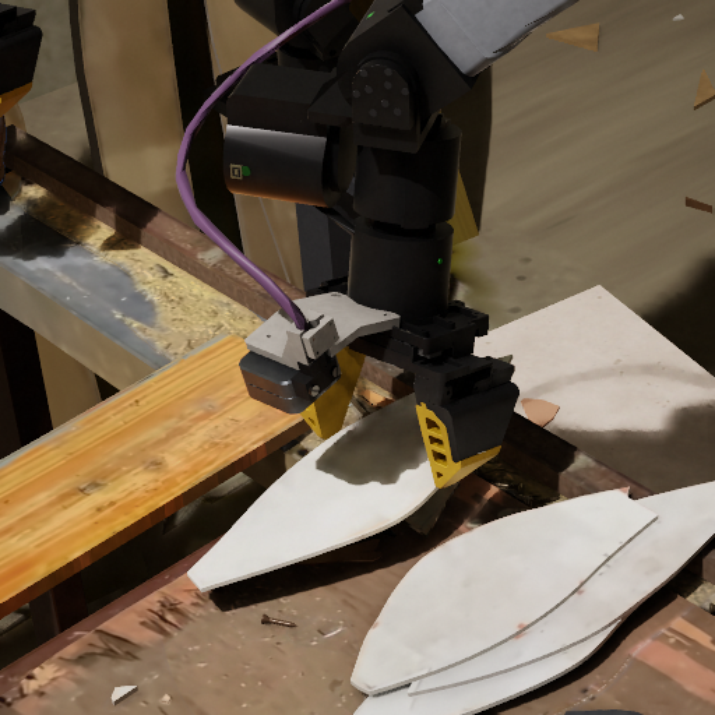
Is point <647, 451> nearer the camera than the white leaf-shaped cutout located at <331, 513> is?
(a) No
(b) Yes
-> (a) No
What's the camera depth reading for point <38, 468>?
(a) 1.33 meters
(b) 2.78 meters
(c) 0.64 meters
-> (a) 1.33 meters
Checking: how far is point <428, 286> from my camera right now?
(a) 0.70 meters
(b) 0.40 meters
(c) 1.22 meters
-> (c) 1.22 meters
